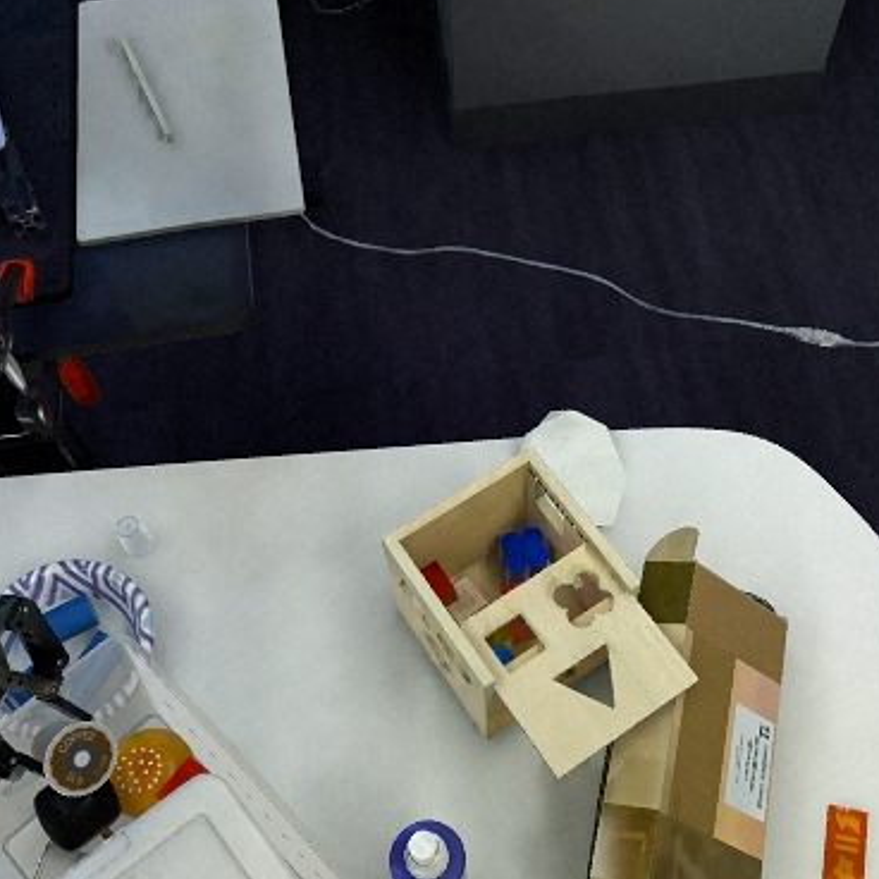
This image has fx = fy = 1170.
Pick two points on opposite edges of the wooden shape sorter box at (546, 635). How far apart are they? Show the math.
Actual size ≈ 21.7 cm
Opposite edges: (451, 496), (616, 738)
Apparent size = √((616 - 451)² + (738 - 496)²) = 293 px
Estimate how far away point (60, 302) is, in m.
0.983
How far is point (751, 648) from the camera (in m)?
0.906
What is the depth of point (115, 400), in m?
1.982
